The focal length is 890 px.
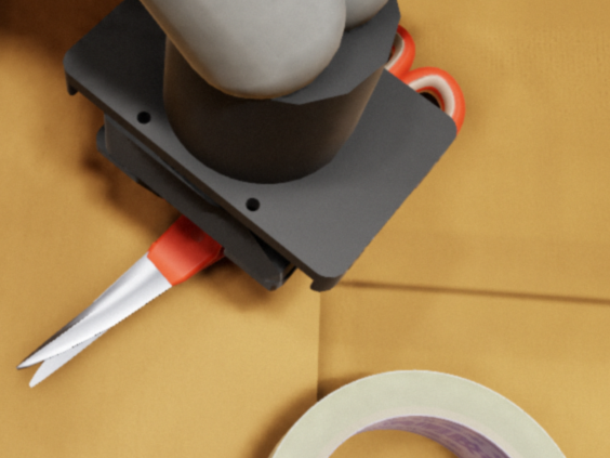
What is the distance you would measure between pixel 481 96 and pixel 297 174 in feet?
0.546

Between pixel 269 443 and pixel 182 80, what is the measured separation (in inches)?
6.23

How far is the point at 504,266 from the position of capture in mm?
367

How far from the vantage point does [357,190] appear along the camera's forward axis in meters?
0.253

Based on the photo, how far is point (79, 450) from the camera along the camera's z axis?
0.322 metres

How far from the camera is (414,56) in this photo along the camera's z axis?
376mm

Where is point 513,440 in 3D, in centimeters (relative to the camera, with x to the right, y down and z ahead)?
(6.5, 6.7, 29.1)

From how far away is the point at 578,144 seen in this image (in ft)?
1.268

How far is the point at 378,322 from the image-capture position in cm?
35.5

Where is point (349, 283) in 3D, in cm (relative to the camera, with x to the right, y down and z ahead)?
(1.8, 2.1, 35.8)

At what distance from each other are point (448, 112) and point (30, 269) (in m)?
0.178

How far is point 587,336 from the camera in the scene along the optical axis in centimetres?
36.2

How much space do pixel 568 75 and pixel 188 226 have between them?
17.9cm

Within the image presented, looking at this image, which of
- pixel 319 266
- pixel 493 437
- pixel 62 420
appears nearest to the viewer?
pixel 319 266

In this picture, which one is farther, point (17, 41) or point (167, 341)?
point (17, 41)

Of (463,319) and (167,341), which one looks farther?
(463,319)

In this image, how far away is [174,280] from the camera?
0.334 metres
